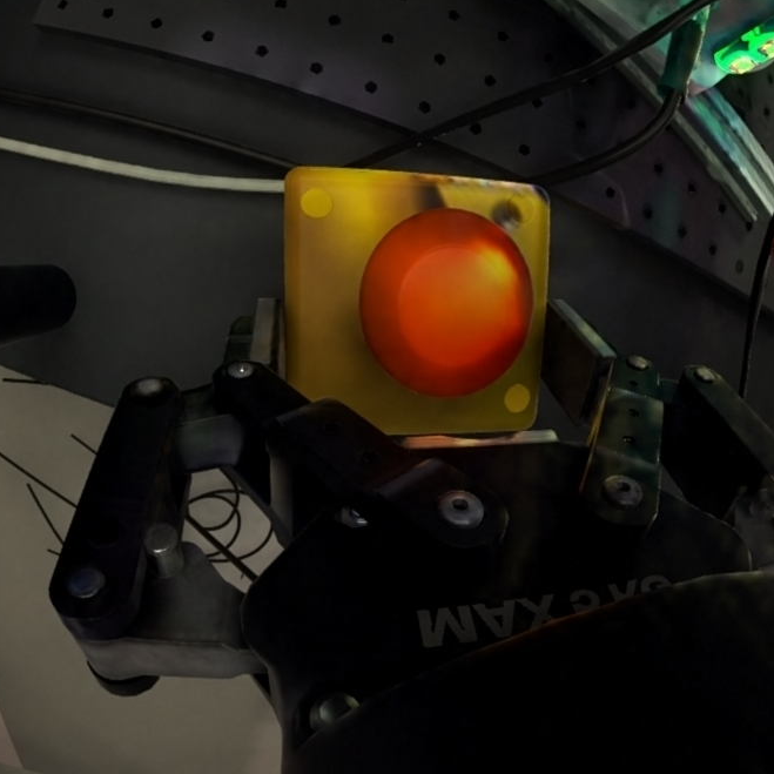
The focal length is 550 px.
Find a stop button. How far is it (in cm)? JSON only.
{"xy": [382, 302], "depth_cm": 10.6}
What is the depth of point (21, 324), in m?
0.19
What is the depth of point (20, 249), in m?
0.24
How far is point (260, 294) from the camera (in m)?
0.25
